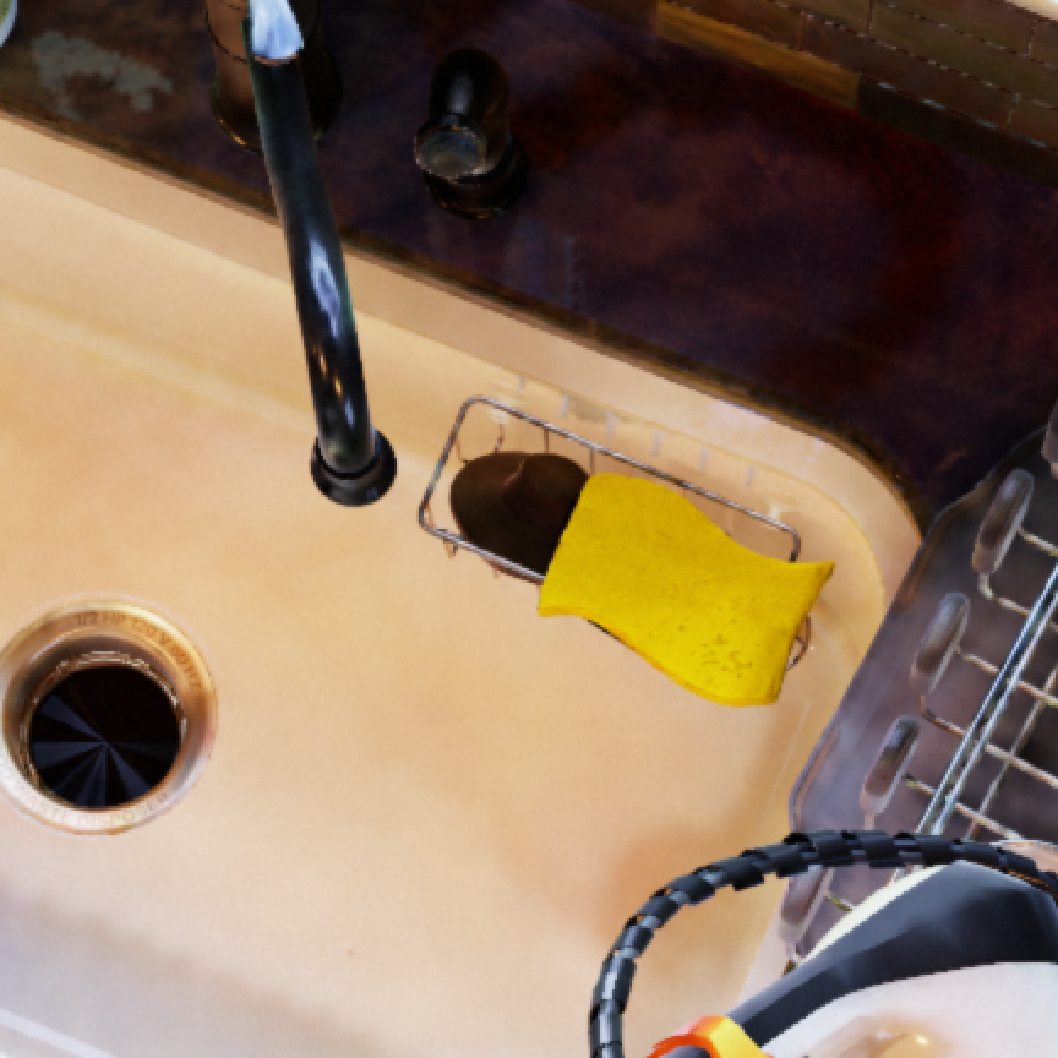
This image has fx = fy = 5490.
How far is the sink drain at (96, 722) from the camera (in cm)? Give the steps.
True size ~ 11.4 cm
Edge pixels: (96, 602), (96, 835)
Size in the image = 835 - 602 = 233 px
Distance = focal length * true size / size in the image = 5490 * 11.4 / 233 = 268.6 cm
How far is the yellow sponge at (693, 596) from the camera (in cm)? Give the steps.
True size ~ 11.6 cm
Edge pixels: (561, 538), (794, 641)
Size in the image = sqrt((794 - 561)**2 + (641 - 538)**2) = 255 px
Distance = focal length * true size / size in the image = 5490 * 11.6 / 255 = 249.7 cm
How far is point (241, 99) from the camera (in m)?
2.431
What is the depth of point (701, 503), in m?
2.575
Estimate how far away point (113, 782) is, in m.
2.684
